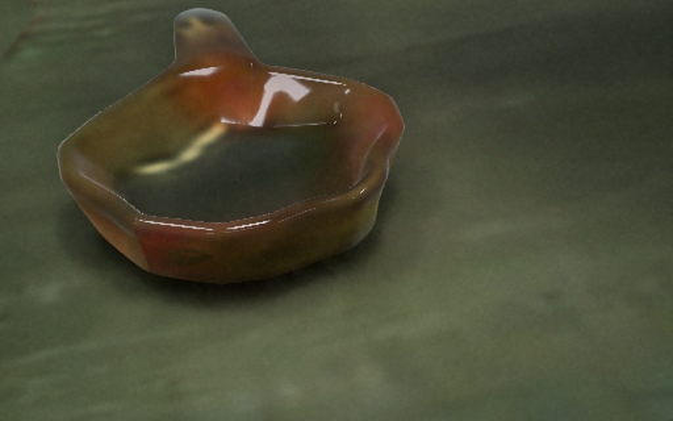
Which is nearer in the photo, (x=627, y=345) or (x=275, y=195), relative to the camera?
(x=627, y=345)

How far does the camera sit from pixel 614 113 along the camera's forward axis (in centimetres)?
56.8

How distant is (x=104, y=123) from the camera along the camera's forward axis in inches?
21.27

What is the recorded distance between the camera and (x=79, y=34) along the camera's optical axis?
621 mm

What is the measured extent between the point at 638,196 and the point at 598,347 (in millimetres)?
60

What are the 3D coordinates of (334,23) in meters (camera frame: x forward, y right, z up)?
(0.617, -0.001, 0.050)

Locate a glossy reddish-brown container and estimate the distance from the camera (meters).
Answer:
(249, 157), 0.537 meters

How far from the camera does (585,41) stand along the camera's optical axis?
600mm

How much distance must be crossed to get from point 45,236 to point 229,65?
6.2 centimetres

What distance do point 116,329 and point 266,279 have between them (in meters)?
0.036

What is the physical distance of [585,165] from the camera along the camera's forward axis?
54.9 centimetres

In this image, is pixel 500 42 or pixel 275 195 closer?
pixel 275 195

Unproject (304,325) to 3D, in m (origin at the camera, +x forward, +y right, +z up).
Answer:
(0.501, -0.007, -0.025)

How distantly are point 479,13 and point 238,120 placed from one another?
96 millimetres

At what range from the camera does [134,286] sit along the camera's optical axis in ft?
1.700

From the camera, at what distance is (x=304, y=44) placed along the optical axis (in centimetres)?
60.8

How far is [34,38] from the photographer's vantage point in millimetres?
621

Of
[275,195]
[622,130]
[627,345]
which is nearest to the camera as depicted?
[627,345]
